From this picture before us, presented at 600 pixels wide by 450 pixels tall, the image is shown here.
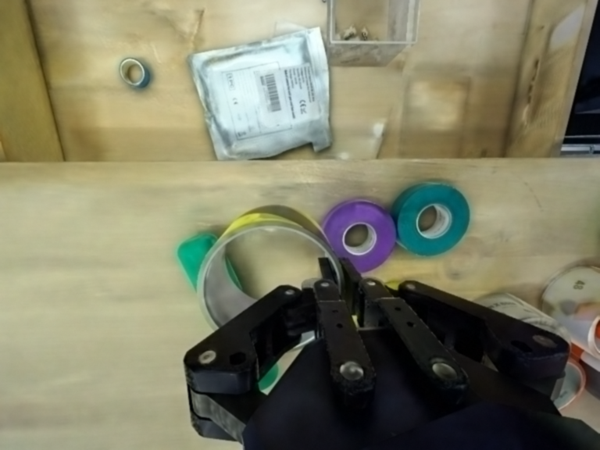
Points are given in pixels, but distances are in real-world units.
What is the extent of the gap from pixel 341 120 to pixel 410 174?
17.2 centimetres

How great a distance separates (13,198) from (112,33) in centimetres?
25.3

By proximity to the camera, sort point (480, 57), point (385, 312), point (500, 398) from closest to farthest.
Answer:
point (500, 398) < point (385, 312) < point (480, 57)

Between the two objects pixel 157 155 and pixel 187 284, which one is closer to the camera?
pixel 187 284

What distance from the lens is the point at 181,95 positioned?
1.156 feet

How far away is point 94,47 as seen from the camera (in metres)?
0.33

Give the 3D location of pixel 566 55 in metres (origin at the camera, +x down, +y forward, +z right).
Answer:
(-0.210, 0.305, 0.332)

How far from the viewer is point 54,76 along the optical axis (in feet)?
1.11

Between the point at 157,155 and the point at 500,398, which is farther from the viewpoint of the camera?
the point at 157,155

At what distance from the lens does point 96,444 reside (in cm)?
30.9

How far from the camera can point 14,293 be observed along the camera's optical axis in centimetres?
25.5

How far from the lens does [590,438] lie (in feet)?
0.12

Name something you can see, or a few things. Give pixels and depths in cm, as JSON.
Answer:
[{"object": "silver bag", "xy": [276, 116], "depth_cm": 35.2}, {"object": "teal tape roll", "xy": [454, 227], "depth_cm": 24.1}]

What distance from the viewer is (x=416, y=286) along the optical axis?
12.0 cm

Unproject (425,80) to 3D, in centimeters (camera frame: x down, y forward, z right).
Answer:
(-21.6, 36.5, 18.7)

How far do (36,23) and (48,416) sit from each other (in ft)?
1.63

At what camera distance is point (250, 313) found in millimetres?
100

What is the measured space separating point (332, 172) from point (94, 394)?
379 mm
